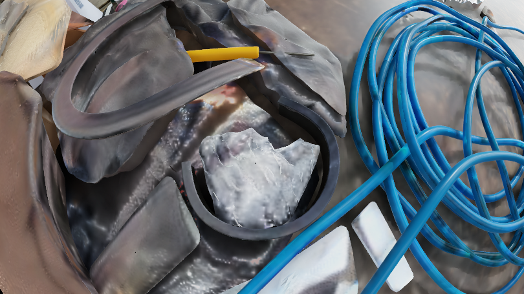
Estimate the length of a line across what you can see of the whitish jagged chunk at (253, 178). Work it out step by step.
Physical size ~ 7.5 cm
Edges: (203, 168), (304, 190)
Size in pixels = sqrt((304 - 203)**2 + (190 - 168)**2) = 103 px
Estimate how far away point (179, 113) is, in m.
0.200
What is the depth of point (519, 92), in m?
0.236
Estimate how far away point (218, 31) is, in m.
0.215
